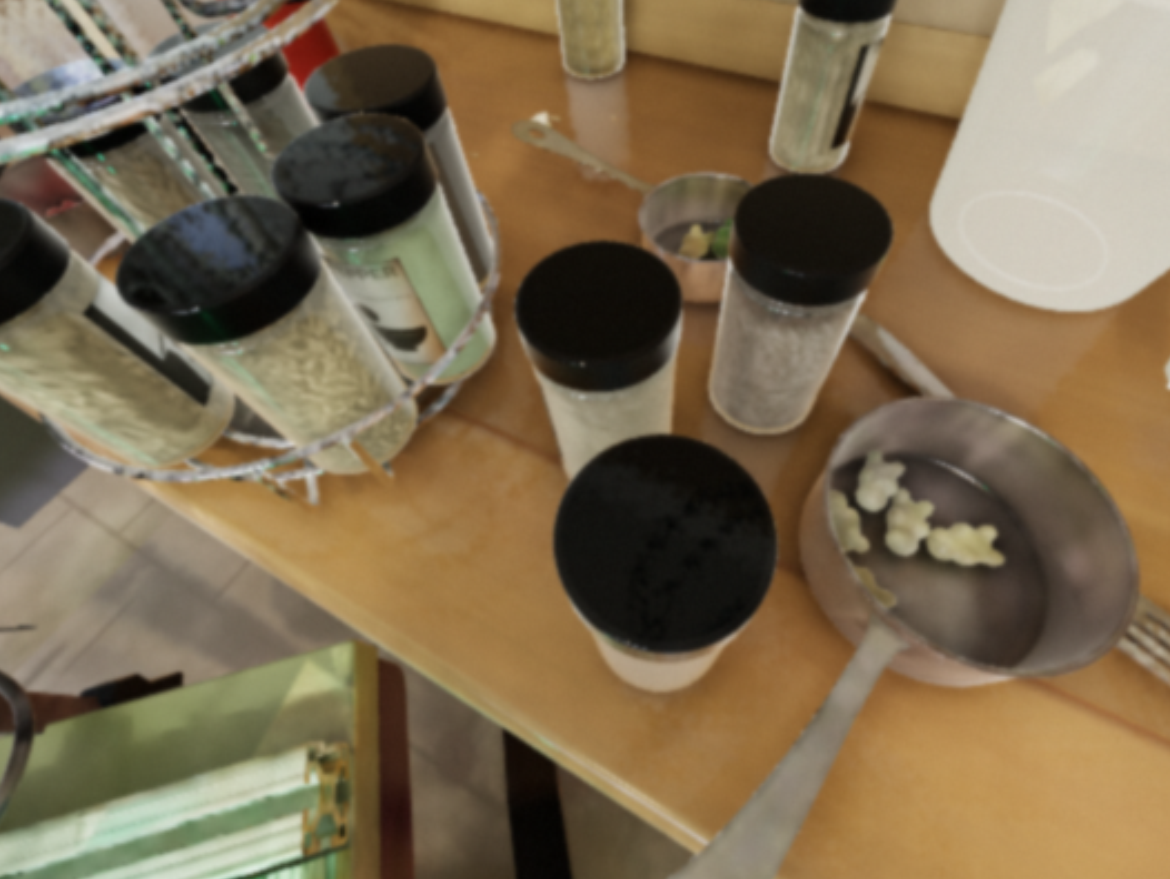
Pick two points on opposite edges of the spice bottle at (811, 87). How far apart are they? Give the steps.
Actual size ≈ 4.0 cm
Opposite edges: (783, 82), (862, 98)
Size in the image = √((862 − 783)² + (98 − 82)²) = 81 px
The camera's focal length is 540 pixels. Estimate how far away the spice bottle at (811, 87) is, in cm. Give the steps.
Distance from the camera = focal length × actual size / size in the image = 540 × 4.0 / 81 = 26.7 cm
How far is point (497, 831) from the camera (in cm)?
85.9
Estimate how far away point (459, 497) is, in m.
0.21
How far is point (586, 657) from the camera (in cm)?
17.8
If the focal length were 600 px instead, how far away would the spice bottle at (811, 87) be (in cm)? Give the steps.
Distance from the camera = focal length × actual size / size in the image = 600 × 4.0 / 81 = 29.6 cm
